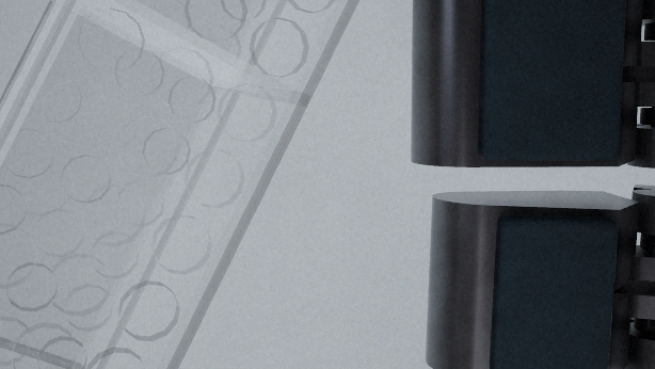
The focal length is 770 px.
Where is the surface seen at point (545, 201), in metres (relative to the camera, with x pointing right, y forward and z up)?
(0.031, 0.108, -0.002)

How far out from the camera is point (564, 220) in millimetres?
100

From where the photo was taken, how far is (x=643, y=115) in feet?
0.36

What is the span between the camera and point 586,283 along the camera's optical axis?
10.0 centimetres

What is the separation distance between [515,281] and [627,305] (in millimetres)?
21

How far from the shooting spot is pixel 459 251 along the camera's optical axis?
104 millimetres

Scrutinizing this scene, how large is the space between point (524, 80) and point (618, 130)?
0.01 meters

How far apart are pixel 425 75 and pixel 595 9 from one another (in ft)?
0.07

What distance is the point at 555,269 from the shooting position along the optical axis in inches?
3.94

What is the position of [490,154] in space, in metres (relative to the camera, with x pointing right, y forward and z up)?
(0.021, 0.098, 0.004)

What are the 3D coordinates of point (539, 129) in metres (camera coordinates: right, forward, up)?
(0.027, 0.098, 0.007)

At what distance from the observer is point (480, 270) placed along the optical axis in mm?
103

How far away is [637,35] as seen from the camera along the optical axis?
105 mm

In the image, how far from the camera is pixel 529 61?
3.81 inches

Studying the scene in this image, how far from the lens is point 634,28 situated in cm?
10.3
